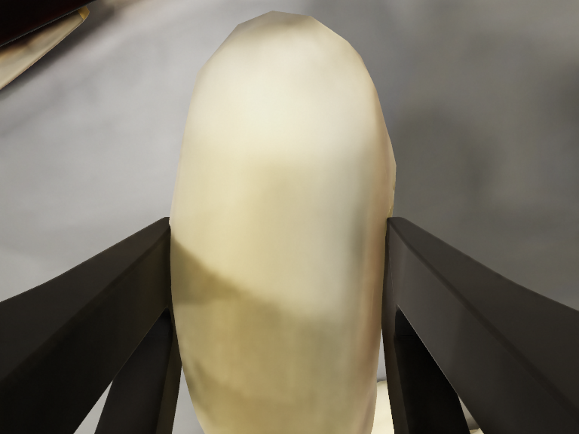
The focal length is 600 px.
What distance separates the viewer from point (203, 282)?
7.4cm

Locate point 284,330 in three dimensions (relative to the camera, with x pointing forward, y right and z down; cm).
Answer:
(7.3, -0.1, 1.4)

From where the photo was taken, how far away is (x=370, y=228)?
3.16 inches

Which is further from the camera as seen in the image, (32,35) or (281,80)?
(32,35)

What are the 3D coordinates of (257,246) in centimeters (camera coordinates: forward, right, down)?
(7.1, -0.4, 0.3)

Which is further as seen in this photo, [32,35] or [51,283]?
[32,35]

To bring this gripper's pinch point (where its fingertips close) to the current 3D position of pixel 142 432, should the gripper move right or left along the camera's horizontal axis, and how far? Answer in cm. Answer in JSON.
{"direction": "left", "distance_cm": 1.7}

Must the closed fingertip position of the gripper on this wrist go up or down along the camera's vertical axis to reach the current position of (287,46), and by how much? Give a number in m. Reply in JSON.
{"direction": "up", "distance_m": 0.027}

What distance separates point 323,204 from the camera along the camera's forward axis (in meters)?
0.072

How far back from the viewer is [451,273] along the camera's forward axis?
0.062 metres

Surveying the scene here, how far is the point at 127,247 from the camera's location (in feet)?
0.235

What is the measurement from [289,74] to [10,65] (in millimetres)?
120

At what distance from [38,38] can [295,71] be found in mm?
112

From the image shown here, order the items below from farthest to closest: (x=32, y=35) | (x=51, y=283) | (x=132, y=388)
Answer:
(x=32, y=35)
(x=132, y=388)
(x=51, y=283)

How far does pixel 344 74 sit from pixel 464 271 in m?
0.030

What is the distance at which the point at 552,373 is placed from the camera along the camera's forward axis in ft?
0.130

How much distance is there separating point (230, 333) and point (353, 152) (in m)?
0.027

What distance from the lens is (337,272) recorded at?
0.242 feet

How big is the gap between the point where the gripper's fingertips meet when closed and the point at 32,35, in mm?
106

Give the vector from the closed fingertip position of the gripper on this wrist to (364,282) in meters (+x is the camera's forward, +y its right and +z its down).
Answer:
(-0.015, 0.011, 0.003)

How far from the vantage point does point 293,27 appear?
0.262ft

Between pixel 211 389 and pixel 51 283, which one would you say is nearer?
pixel 51 283

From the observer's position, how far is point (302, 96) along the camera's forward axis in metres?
0.073

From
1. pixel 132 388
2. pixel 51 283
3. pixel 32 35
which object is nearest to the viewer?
pixel 51 283

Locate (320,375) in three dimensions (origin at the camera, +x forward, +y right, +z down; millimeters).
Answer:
(78, 4, 21)
